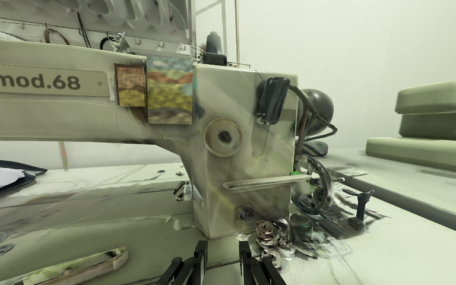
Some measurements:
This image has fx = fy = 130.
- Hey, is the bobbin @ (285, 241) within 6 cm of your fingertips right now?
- No.
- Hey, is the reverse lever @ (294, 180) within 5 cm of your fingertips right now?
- No.
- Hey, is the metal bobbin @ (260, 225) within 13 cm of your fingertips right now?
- Yes.
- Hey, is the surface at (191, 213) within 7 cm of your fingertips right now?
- No.
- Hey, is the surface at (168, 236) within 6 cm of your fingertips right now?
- No.
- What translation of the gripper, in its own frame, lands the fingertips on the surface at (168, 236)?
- 7.4 cm to the left, 1.7 cm down, 5.0 cm forward.
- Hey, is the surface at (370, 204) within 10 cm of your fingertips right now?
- No.
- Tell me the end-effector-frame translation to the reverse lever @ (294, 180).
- 8.3 cm to the right, 5.9 cm up, 2.3 cm forward.
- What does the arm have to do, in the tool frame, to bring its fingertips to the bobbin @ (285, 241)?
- 7.3 cm to the right, 1.4 cm down, 3.3 cm forward.
